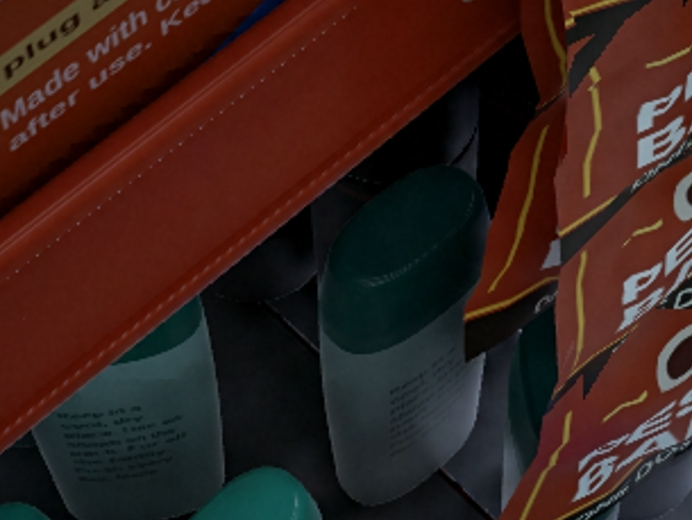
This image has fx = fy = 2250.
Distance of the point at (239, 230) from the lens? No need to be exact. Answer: 37 cm
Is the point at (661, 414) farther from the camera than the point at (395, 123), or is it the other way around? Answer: the point at (661, 414)
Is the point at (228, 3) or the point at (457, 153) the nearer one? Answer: the point at (228, 3)
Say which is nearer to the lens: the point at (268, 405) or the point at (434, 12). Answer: the point at (434, 12)
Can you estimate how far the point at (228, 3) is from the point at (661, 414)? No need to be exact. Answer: 18 cm
